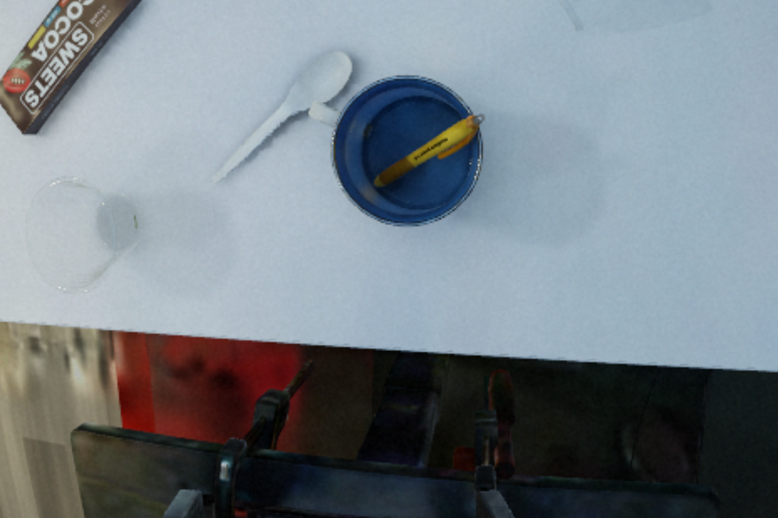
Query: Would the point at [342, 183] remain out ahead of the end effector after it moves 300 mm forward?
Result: No.
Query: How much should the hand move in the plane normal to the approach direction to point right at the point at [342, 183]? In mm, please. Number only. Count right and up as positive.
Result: (-1, 126)
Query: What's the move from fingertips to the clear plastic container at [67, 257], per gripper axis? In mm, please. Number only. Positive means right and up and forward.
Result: (-241, 80, 319)
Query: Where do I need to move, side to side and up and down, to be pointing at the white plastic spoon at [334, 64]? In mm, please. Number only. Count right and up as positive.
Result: (-8, 228)
